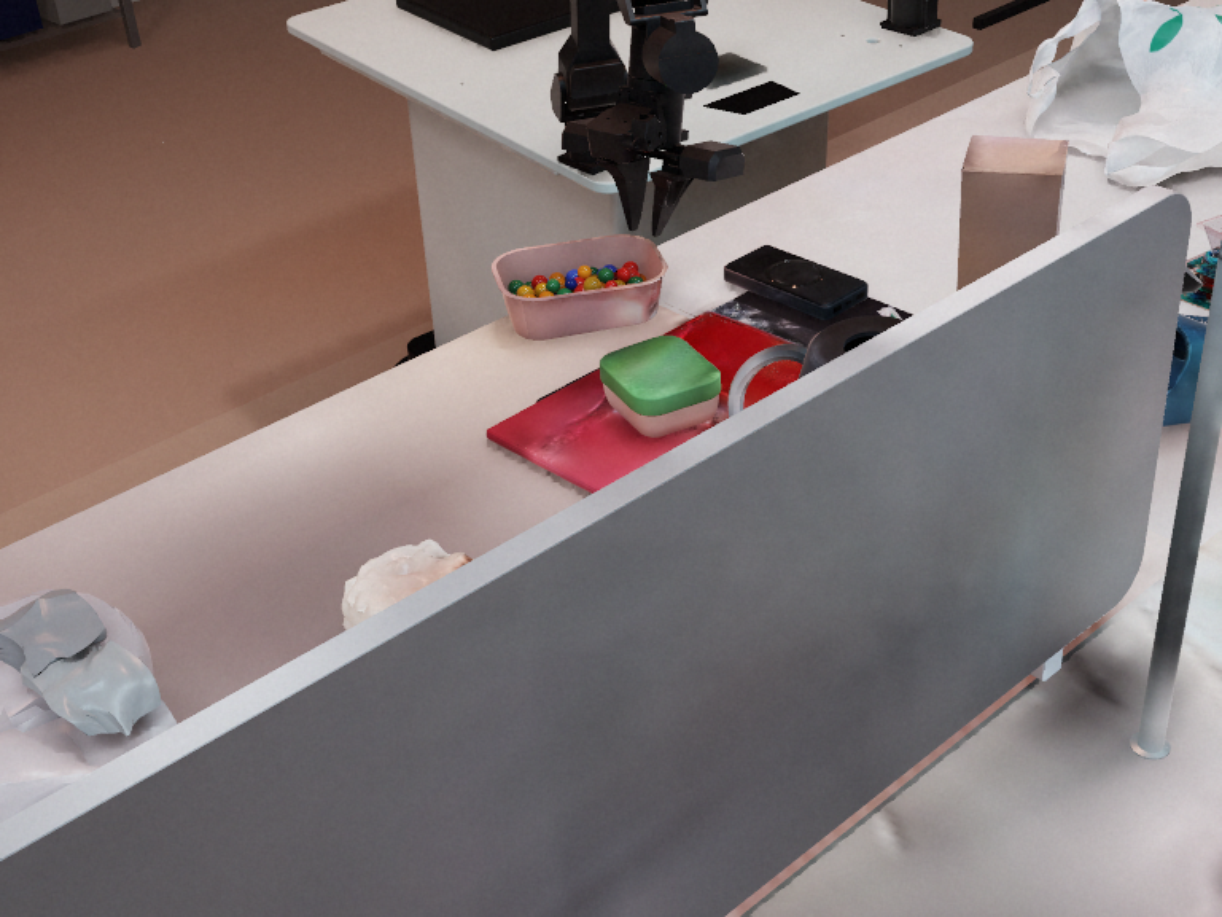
**I'm about to grab the green rounded block at pixel column 665, row 403. How wide is it? (in centimetres) Tell me briefly.**
About 10 cm across.

**How much distance separates the camera from the green rounded block at pixel column 665, row 403? (in centimetres) Tell me briefly.**
That's 135 cm.

